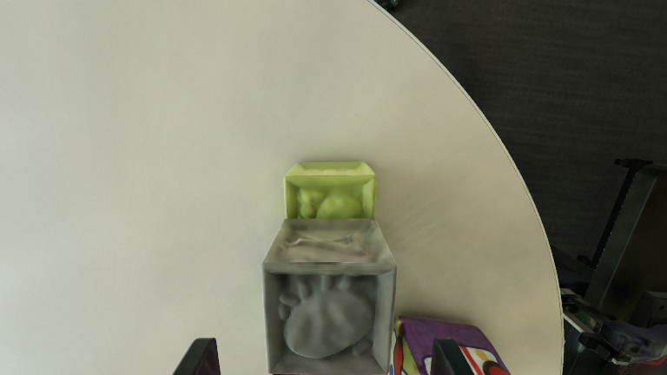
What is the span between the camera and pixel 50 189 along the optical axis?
0.685 feet

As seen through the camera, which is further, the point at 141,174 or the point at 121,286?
the point at 121,286

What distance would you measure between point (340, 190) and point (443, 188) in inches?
3.91

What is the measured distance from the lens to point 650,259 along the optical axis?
305 millimetres

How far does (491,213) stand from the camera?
0.708ft

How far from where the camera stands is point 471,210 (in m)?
0.215

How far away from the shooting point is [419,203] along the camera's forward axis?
8.40 inches

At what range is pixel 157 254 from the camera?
224 millimetres

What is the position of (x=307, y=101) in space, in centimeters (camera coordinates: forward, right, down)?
(19.3, -1.9, -6.3)

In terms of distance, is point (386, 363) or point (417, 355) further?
point (417, 355)

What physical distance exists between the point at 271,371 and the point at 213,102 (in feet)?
0.570

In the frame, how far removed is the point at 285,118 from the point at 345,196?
0.082 meters

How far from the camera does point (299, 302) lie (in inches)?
4.35

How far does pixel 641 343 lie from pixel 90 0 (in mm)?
561

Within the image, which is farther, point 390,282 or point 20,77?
point 20,77

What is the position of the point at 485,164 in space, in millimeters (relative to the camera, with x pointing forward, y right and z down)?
(206, 119, -18)

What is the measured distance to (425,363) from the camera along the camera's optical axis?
187 mm
